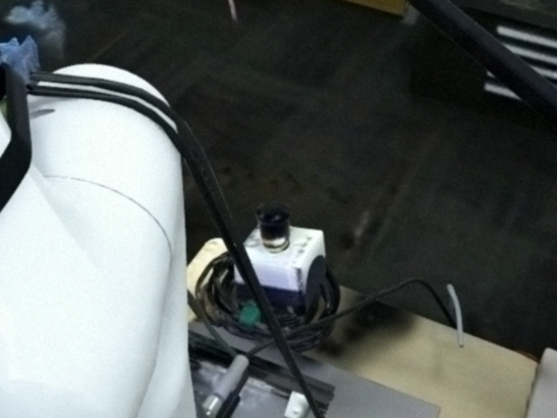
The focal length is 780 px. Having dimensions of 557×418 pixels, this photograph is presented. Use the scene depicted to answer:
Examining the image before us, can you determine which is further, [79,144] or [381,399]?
[381,399]

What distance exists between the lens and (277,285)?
80.4 cm

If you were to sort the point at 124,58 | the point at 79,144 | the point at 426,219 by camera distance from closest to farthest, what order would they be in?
the point at 79,144, the point at 426,219, the point at 124,58

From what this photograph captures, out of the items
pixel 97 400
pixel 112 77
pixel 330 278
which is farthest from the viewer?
pixel 330 278

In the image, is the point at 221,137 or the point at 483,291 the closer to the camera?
the point at 483,291

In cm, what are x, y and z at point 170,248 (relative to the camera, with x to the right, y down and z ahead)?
(-5.9, 2.2, 42.6)

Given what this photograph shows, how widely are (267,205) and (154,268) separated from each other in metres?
0.411

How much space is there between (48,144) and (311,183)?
186.5 cm

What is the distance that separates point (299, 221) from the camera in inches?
84.58

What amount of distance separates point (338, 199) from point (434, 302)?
429 mm

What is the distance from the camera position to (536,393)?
780mm

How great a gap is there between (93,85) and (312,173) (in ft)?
6.133

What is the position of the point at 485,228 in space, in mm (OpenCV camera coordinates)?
(577, 54, 2135)

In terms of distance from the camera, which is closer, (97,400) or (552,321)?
(97,400)

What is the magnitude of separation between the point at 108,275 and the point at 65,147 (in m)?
0.082

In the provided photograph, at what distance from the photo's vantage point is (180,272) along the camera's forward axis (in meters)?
0.488

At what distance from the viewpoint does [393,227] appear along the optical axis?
7.004ft

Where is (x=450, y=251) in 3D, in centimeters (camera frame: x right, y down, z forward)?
(46.2, 11.6, 207.2)

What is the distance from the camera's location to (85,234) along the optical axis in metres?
0.358

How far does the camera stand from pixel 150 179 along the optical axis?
0.419m

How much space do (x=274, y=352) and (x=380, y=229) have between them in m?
1.337

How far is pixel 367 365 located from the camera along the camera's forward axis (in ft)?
2.726

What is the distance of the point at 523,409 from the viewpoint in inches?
31.22
